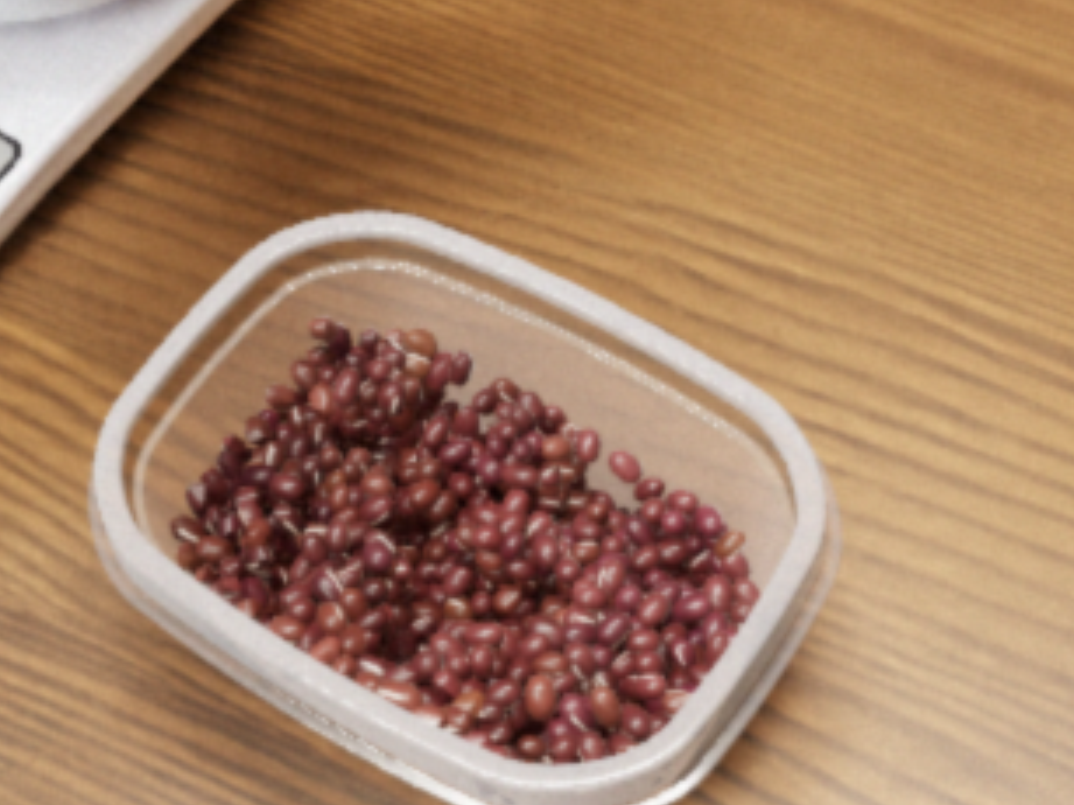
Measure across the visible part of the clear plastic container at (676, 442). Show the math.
True span ≈ 16.2 cm
Edge pixels: (168, 337), (765, 696)
Span in pixels = √((765 - 168)² + (696 - 337)²) = 697 px
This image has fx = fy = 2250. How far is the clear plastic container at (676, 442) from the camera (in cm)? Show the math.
Depth = focal length · true span / span in pixels = 2250 · 16.2 / 697 = 52.3 cm
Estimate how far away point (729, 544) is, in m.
0.525
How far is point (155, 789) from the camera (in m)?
0.546
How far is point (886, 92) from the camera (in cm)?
65.0
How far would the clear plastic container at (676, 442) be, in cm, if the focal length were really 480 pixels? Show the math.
Depth = focal length · true span / span in pixels = 480 · 16.2 / 697 = 11.2 cm
